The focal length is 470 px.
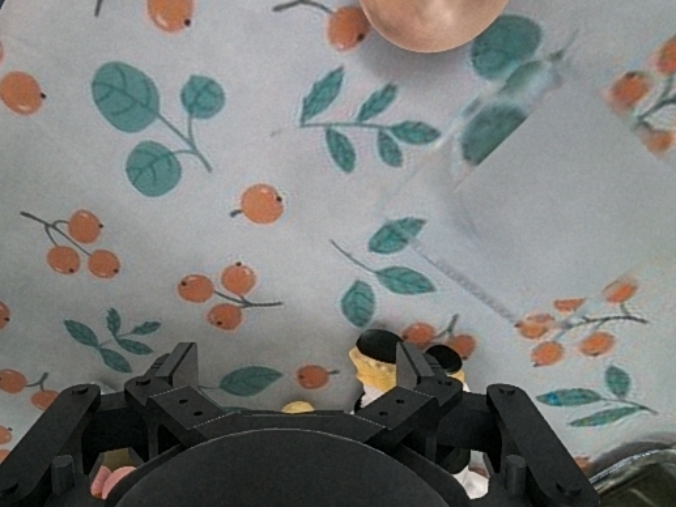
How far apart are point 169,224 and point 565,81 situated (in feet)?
0.732

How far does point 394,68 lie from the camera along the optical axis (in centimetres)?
23.3

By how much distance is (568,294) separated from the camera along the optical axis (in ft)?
1.003

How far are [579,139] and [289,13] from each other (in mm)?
162

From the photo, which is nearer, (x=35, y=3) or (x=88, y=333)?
(x=35, y=3)

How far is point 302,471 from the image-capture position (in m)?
0.071

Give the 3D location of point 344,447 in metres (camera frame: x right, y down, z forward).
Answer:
(0.001, 0.032, 0.080)

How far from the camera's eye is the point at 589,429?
0.368 metres

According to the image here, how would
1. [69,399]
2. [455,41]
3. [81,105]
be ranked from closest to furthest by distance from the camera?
[69,399], [455,41], [81,105]

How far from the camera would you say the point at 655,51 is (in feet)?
0.773

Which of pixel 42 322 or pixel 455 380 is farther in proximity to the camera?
pixel 42 322

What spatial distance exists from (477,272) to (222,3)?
0.205 meters

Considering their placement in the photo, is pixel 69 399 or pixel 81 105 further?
pixel 81 105

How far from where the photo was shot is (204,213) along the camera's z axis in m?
0.267

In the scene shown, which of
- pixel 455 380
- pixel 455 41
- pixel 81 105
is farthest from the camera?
pixel 81 105

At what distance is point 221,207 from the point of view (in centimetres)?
26.5

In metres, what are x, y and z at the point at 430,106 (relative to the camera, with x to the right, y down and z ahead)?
(0.047, -0.075, 0.243)

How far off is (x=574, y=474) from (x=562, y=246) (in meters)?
0.198

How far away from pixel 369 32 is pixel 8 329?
0.958 feet

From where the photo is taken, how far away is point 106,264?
280 millimetres

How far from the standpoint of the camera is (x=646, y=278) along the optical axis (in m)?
0.302

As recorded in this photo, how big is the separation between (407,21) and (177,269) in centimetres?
19.1

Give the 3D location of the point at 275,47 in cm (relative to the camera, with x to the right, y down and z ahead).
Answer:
(-3.1, -10.0, 22.5)
